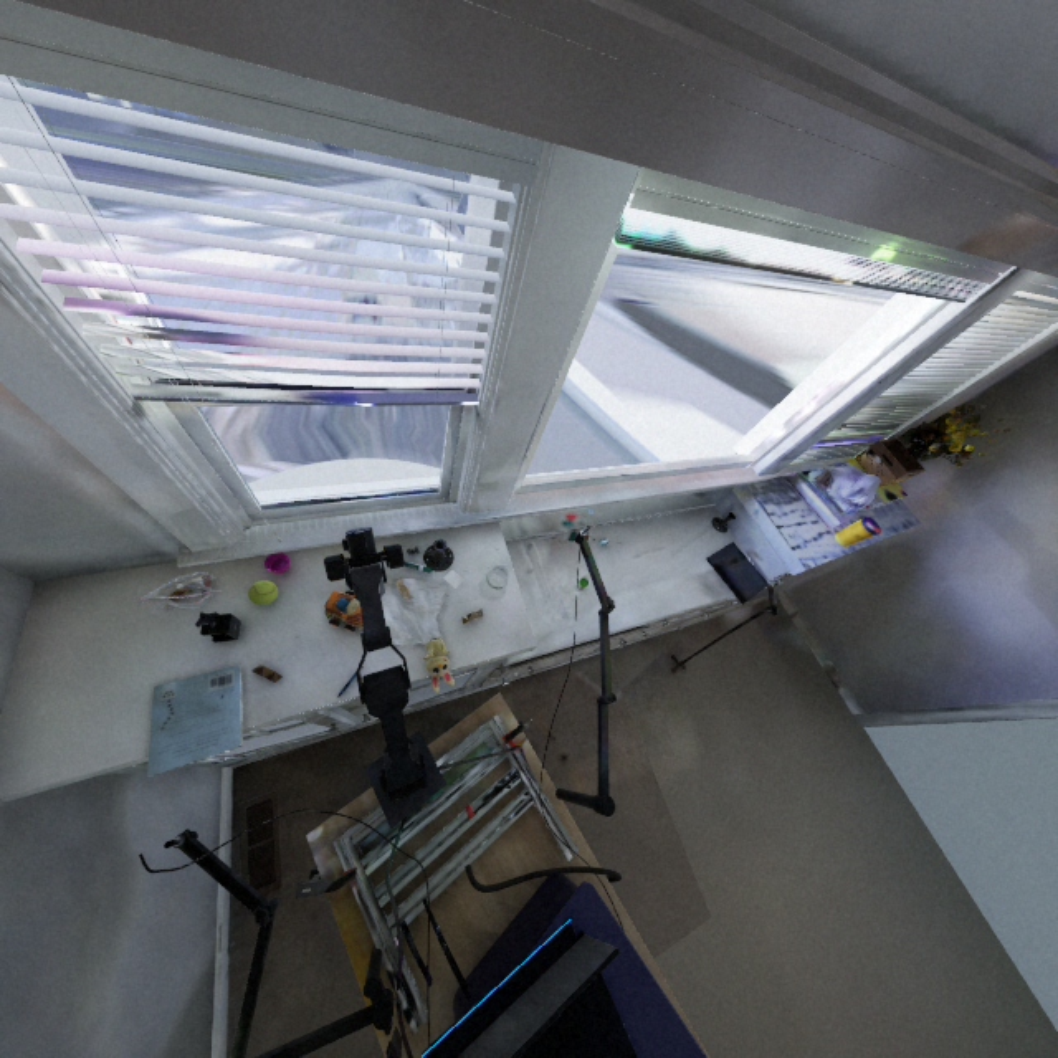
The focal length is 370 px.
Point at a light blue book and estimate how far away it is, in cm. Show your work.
Pixel: (189, 713)
Endpoints: (183, 679), (203, 758)
Span in the image = √((203 - 183)² + (758 - 679)²) = 81 px
Real span ≈ 18.3 cm
Distance from the camera = focal length · real span / span in the image = 370 · 18.3 / 81 = 83.6 cm
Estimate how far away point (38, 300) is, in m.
0.454
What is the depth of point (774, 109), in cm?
49.9
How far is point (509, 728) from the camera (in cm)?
119.7
